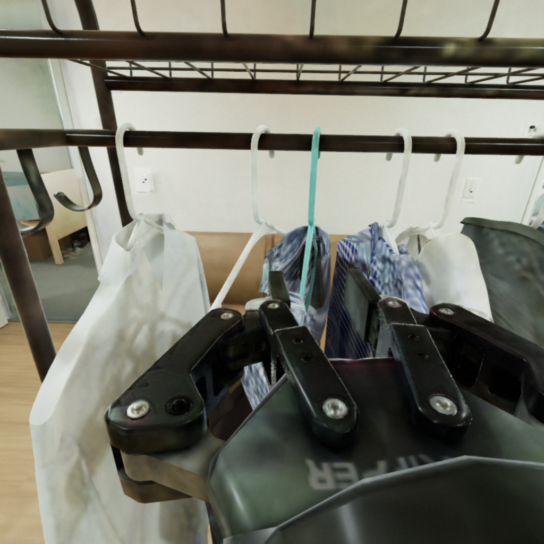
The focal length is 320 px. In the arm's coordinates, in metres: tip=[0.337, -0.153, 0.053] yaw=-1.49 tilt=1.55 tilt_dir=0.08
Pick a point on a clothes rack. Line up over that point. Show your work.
Clothes rack: pixel (367, 46)
Spot straight below the gripper: (302, 433)
Offset right in the picture ≈ 0.042 m
Offset up in the picture ≈ 0.092 m
Picture right, in the arm's axes = (cos(yaw), sin(yaw)) = (cos(-1.49), sin(-1.49)) = (0.081, -0.997)
Picture up, in the arm's axes = (-sin(yaw), cos(yaw)) = (0.997, 0.081)
Move = offset right × picture right + offset up × picture up = 0.042 × (0.081, -0.997) + 0.092 × (0.997, 0.081) = (0.095, -0.034) m
Goal = tip + move = (0.337, -0.153) + (0.095, -0.034) = (0.432, -0.187) m
Length of the move = √(0.095² + (-0.034)²) = 0.101 m
Lined up before the move (within 0.02 m)? 0.101 ≥ 0.02, so no
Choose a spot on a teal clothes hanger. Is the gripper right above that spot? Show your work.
Teal clothes hanger: pixel (311, 231)
Spot straight below the gripper: (302, 433)
Offset right in the picture ≈ 0.030 m
Offset up in the picture ≈ 0.188 m
Picture right, in the arm's axes = (cos(yaw), sin(yaw)) = (cos(-1.49), sin(-1.49)) = (0.081, -0.997)
Picture up, in the arm's axes = (-sin(yaw), cos(yaw)) = (0.997, 0.081)
Move = offset right × picture right + offset up × picture up = 0.030 × (0.081, -0.997) + 0.188 × (0.997, 0.081) = (0.190, -0.015) m
Goal = tip + move = (0.337, -0.153) + (0.190, -0.015) = (0.527, -0.168) m
Length of the move = √(0.190² + (-0.015)²) = 0.191 m
Lined up (within 0.02 m)? 0.191 ≥ 0.02, so no
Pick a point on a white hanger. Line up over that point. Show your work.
White hanger: pixel (258, 234)
Spot straight below the gripper: (302, 433)
Offset right in the picture ≈ -0.030 m
Offset up in the picture ≈ 0.191 m
Picture right, in the arm's axes = (cos(yaw), sin(yaw)) = (cos(-1.49), sin(-1.49)) = (0.081, -0.997)
Picture up, in the arm's axes = (-sin(yaw), cos(yaw)) = (0.997, 0.081)
Move = offset right × picture right + offset up × picture up = -0.030 × (0.081, -0.997) + 0.191 × (0.997, 0.081) = (0.188, 0.045) m
Goal = tip + move = (0.337, -0.153) + (0.188, 0.045) = (0.525, -0.108) m
Length of the move = √(0.188² + 0.045²) = 0.193 m
Lined up before the move (within 0.02 m)? 0.193 ≥ 0.02, so no
